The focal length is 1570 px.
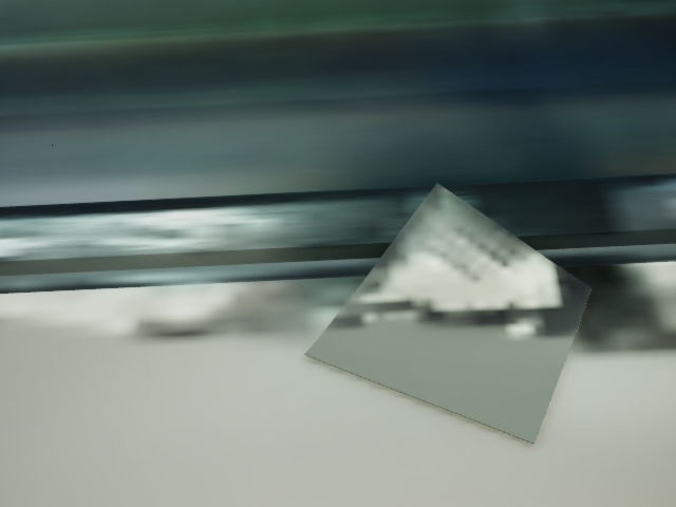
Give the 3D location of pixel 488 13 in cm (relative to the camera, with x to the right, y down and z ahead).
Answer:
(10.9, -17.4, 113.8)

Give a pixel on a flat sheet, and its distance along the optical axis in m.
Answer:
(479, 285), 0.842 m

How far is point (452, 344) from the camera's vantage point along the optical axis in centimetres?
80.4

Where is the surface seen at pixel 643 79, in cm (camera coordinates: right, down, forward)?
(20.3, -11.5, 104.2)

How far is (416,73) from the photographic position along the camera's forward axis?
106.8 centimetres

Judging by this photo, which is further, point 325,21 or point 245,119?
point 325,21

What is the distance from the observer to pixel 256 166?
0.979 meters

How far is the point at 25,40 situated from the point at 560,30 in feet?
1.268

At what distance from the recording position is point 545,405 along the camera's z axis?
762mm

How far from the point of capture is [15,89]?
3.553 ft

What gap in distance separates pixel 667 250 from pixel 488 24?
12.11 inches

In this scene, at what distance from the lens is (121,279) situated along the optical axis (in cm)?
88.0

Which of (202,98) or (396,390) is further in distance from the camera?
(202,98)

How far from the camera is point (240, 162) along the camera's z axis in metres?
0.984

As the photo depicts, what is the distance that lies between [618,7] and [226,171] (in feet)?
1.110

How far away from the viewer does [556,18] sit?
1.125 m

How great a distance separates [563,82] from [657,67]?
67 millimetres

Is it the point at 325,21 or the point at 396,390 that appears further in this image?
the point at 325,21
